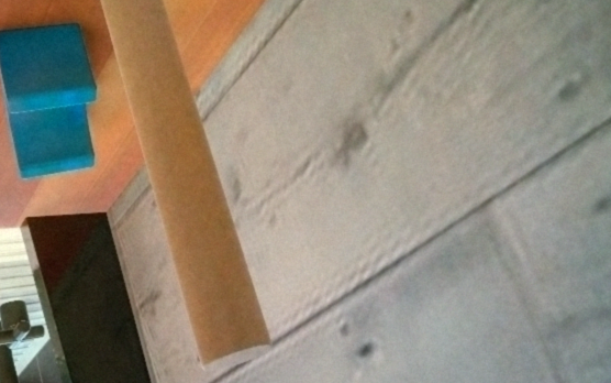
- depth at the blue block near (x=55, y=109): 27.9 cm
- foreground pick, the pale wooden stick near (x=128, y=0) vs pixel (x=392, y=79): The pale wooden stick near (x=128, y=0)
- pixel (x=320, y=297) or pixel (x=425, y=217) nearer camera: Pixel (x=425, y=217)
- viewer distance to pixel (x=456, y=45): 21.0 cm
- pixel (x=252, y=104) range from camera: 29.4 cm
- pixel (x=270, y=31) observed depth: 28.2 cm
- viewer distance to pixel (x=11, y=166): 33.1 cm
